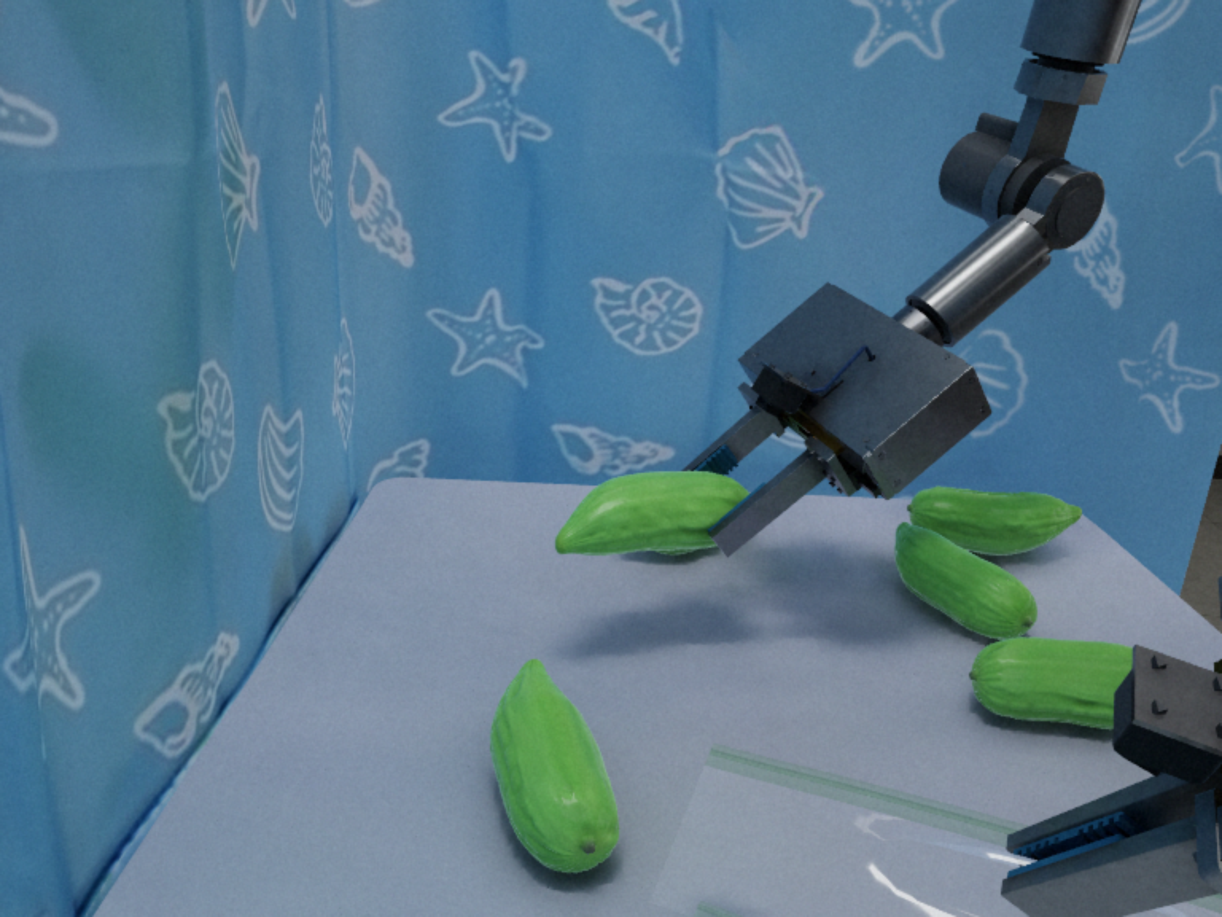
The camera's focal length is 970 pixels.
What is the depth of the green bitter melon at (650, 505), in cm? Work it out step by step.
True size ≈ 4.8 cm
Edges: (648, 472), (653, 550)
Size in pixels = √((653 - 648)² + (550 - 472)²) = 78 px
Depth = focal length · true size / size in pixels = 970 · 4.8 / 78 = 59.7 cm
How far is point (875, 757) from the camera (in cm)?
54.3
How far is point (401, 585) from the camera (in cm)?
70.9
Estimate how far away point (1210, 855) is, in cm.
25.2
